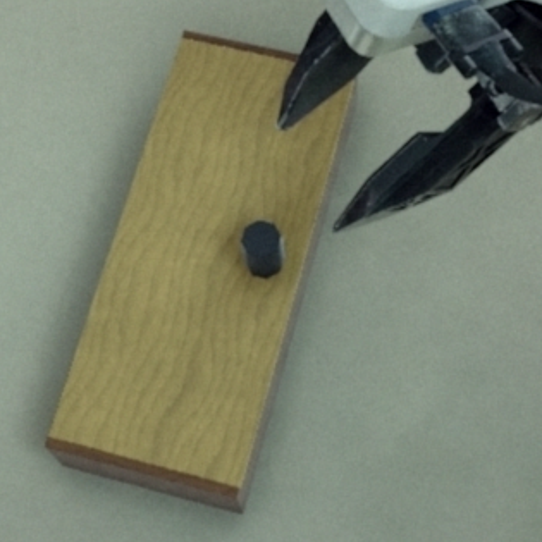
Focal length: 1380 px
The depth of the box at (184, 400) is 50.0cm.
The spot at pixel (420, 530) appears at a camera distance of 51.3cm.
The Euclidean distance from the box at (184, 400) to the spot at pixel (227, 200) measures 7.9cm.
The camera is separated from the spot at pixel (227, 200) by 52.6cm.
The direct distance between the spot at pixel (61, 221) and the spot at pixel (150, 62) works out to 8.0cm.
The distance from the camera to the spot at pixel (258, 453) is 52.0cm.
The spot at pixel (61, 221) appears at a camera distance of 56.3cm.
As far as I can tell, the spot at pixel (150, 62) is 58.6cm from the camera.
